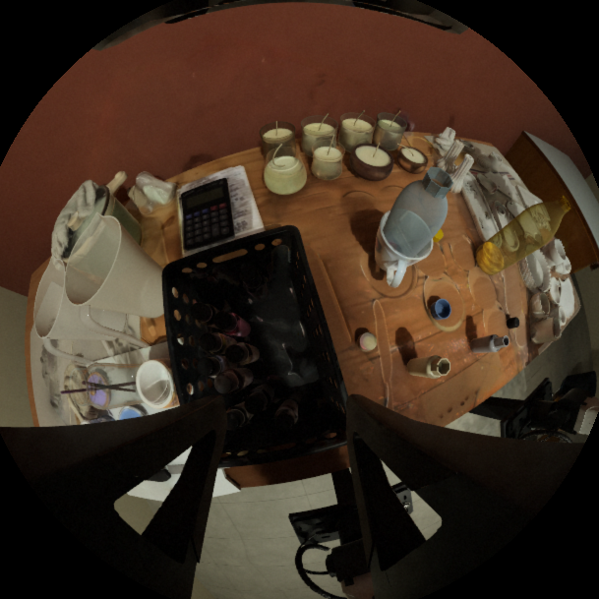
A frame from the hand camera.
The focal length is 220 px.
Input: depth from camera for the calculator seen at (x=199, y=205)
Use inches.
Output: about 14.7 inches
Input: Quick one: depth of the yellow bottle seen at (x=511, y=247)? Use inches.
Output: about 9.8 inches
Input: Camera distance of the point at (x=465, y=147)? Use inches.
Output: about 16.9 inches
Input: Seen from the camera, which is farther off, the point at (x=275, y=507) or the point at (x=145, y=487)?
Output: the point at (x=275, y=507)
Input: From the camera, how far is the point at (x=250, y=337)? Use inches.
Output: about 13.0 inches
Input: How far does the camera sit from the point at (x=210, y=249)? Use inches.
Output: about 10.1 inches
Input: In this image, is the point at (x=309, y=427) over 4.2 inches away from the camera? Reply YES or NO.
Output: YES
